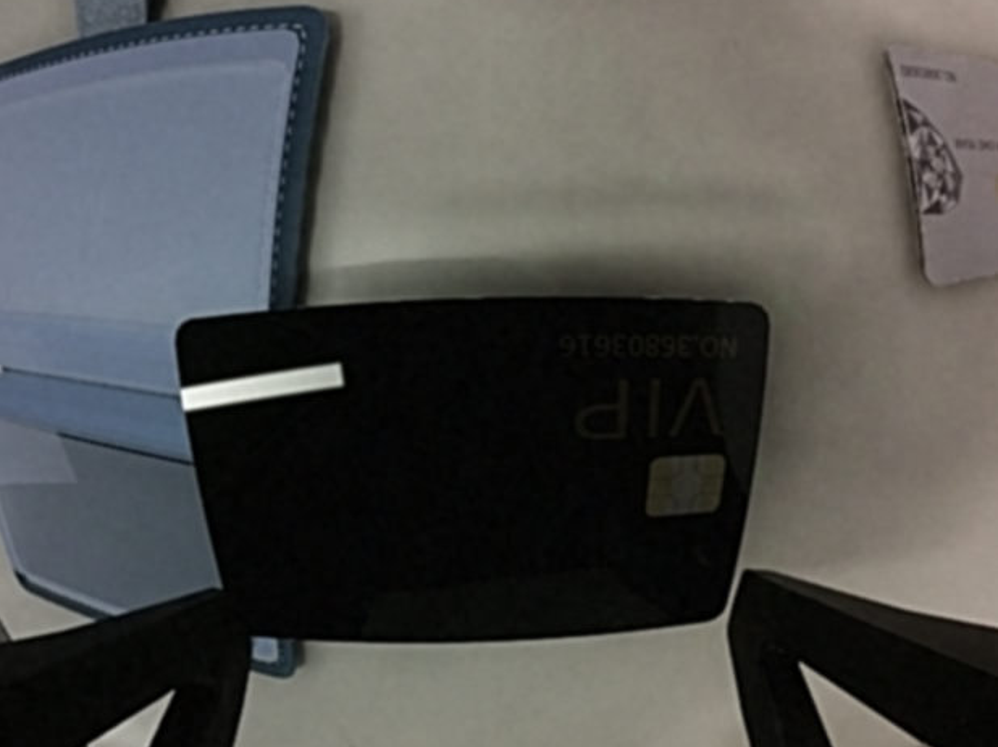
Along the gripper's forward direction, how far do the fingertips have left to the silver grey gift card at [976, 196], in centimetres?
approx. 1.6 centimetres
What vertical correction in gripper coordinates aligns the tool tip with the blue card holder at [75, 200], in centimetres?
up: 7.7 centimetres
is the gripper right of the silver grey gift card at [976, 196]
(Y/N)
N
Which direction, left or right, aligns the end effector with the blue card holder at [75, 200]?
left
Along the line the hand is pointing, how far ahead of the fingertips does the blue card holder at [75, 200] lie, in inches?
approx. 0.8 inches
